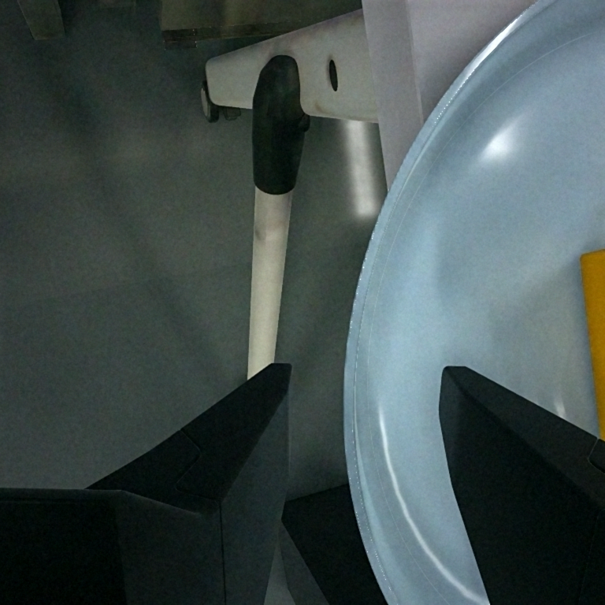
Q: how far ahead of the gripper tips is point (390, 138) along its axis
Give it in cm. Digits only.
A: 5.9
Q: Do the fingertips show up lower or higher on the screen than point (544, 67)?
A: lower
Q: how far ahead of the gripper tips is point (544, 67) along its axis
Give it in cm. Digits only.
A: 4.7
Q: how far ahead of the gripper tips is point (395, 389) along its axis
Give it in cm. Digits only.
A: 1.8
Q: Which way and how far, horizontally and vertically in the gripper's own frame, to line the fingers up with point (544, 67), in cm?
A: 4.1 to the right / 5.7 up
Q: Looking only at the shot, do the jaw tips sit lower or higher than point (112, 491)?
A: higher
